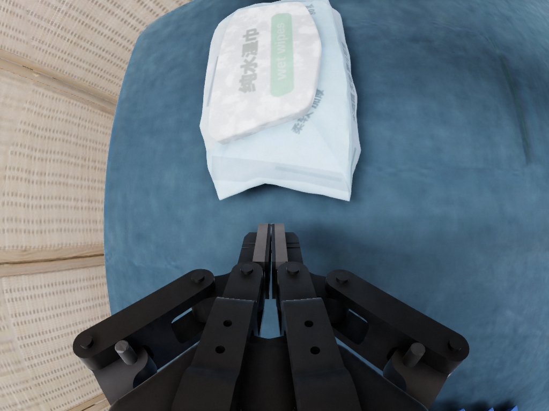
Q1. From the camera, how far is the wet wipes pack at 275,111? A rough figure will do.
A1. ~14 cm

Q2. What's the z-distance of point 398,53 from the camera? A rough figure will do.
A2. ~16 cm

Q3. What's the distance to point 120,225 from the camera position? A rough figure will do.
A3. ~25 cm

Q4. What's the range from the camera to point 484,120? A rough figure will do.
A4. ~13 cm

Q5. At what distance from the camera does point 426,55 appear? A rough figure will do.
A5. ~15 cm

